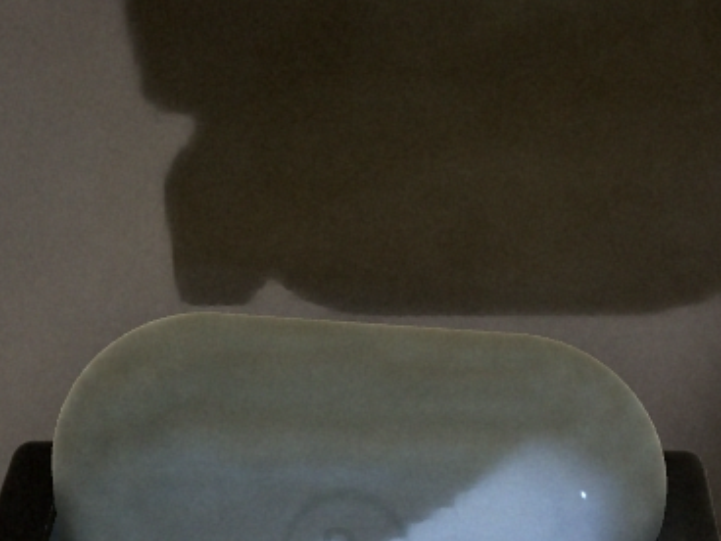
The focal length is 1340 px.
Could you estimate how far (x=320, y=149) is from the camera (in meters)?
0.15

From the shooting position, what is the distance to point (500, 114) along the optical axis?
144mm

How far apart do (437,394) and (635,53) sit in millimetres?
44

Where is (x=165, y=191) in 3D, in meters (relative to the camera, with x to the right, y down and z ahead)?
(-0.022, -0.009, 0.151)

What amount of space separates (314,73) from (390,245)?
0.02 m

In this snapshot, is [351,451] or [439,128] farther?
[439,128]

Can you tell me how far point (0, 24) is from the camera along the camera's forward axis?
0.456 feet

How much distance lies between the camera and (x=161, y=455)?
12.1 cm

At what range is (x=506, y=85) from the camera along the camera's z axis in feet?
0.46

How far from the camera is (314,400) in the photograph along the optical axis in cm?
12.0

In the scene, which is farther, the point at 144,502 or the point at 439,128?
the point at 439,128

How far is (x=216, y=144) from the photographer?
0.483 ft

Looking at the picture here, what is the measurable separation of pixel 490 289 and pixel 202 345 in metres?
0.05

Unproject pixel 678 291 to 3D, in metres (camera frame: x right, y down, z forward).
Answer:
(0.038, 0.002, 0.158)

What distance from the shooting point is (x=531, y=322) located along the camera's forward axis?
0.16m

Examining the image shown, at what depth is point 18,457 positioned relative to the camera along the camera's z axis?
0.14 meters

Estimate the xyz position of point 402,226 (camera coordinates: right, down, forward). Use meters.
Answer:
(0.005, -0.005, 0.153)

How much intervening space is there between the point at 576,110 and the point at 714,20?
17 mm

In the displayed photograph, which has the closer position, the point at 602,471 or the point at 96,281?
the point at 602,471

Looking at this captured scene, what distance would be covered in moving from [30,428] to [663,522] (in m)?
0.09

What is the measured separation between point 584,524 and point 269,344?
0.108 feet
